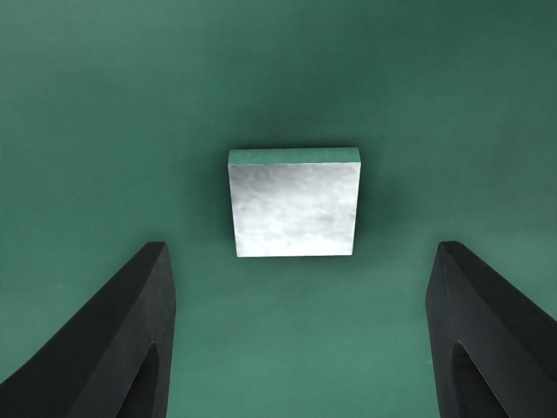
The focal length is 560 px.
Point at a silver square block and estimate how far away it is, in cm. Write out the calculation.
Pixel: (265, 212)
Endpoints: (231, 203), (357, 201)
Apparent size = sqrt((357 - 231)^2 + (203 - 201)^2) = 126 px
Physical size: about 2.0 cm
Distance = focal length * physical size / apparent size = 560 * 2.0 / 126 = 8.9 cm
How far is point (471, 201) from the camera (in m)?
0.09
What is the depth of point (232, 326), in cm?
11.7
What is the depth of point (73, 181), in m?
0.09
